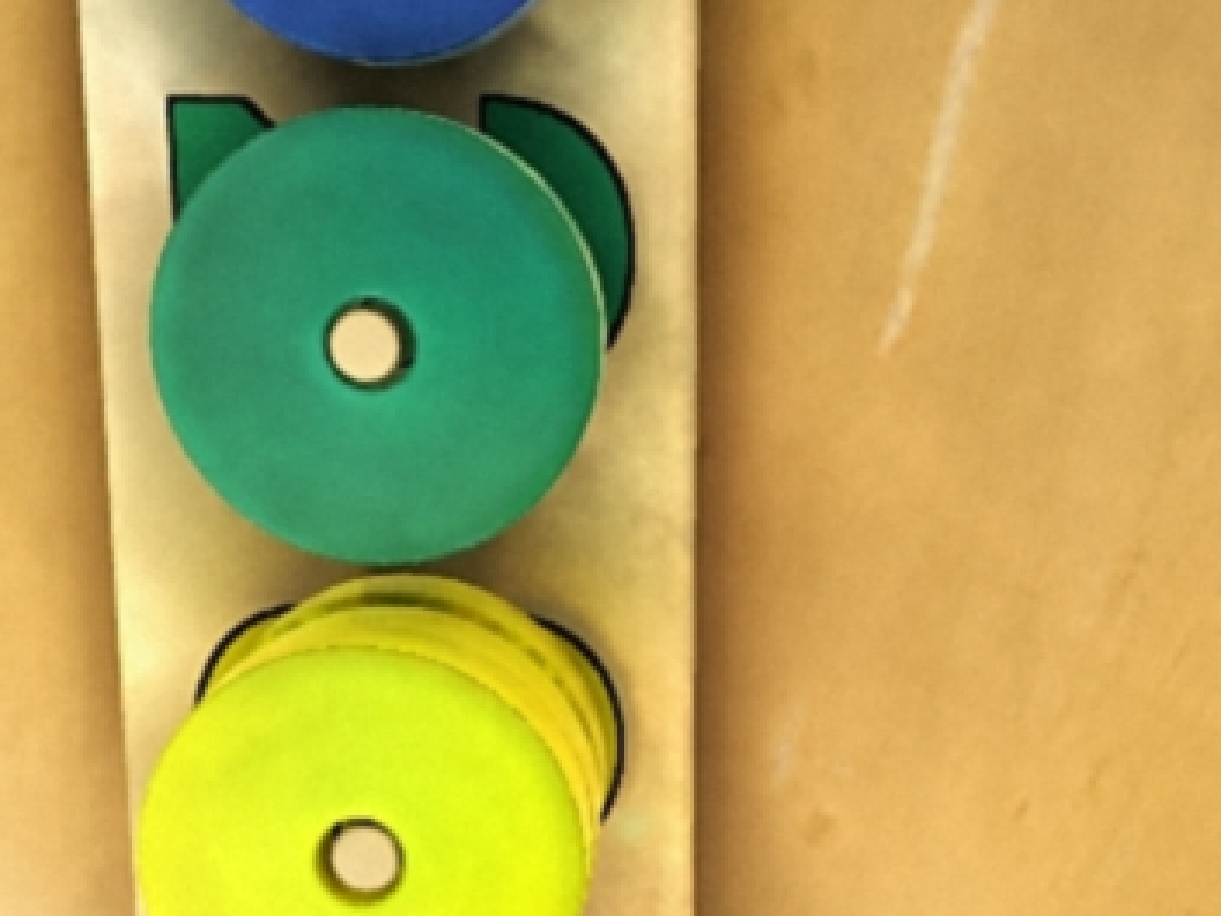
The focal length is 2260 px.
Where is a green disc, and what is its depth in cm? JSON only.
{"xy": [279, 244], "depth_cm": 18.1}
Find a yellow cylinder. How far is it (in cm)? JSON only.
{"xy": [497, 612], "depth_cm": 20.4}
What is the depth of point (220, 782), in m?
0.183
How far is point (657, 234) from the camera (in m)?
0.202
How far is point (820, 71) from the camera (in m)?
0.210
